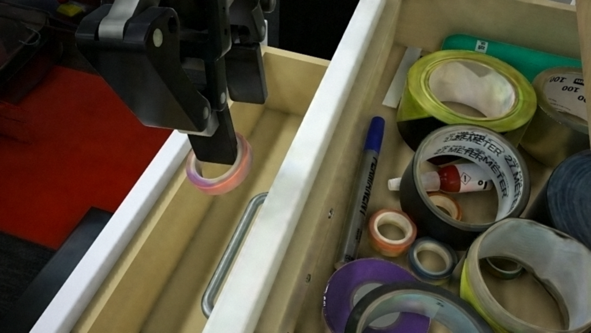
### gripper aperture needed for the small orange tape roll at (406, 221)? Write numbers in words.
Four centimetres.

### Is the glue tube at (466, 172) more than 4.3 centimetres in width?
No.

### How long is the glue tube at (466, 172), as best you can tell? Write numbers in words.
Four centimetres.

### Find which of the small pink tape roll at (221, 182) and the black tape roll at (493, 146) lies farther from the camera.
The black tape roll.

